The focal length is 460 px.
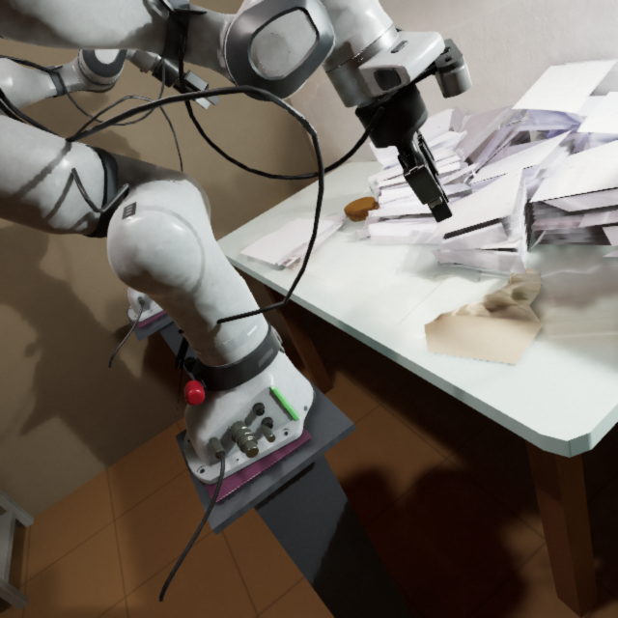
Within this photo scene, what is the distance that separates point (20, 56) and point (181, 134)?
534 mm

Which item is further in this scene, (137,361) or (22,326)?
(137,361)

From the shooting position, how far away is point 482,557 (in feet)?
3.764

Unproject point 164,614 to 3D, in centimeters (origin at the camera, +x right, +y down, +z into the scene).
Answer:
(-42.7, 90.4, 134.6)

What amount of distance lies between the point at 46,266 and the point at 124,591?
1.143 metres

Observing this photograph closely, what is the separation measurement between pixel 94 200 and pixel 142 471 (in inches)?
64.93

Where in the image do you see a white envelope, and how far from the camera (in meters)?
(562, 98), 0.860 meters

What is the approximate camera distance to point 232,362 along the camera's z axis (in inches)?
24.43

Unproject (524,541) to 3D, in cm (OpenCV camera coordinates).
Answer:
(54.1, 58.2, 114.1)

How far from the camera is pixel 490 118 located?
1.011m

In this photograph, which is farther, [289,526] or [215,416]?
[289,526]

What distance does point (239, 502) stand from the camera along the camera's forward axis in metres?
0.615

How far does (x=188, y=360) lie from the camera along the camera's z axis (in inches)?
26.81

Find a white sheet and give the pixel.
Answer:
(539, 151)

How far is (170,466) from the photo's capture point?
186.5 centimetres

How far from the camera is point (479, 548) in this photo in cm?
116.6

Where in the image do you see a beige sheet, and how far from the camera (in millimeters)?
(498,330), 693 millimeters

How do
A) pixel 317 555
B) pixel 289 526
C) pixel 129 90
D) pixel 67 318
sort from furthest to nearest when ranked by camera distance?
pixel 67 318 → pixel 129 90 → pixel 317 555 → pixel 289 526

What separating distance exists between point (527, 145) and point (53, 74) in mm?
1113

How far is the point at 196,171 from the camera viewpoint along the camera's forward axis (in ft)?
5.904
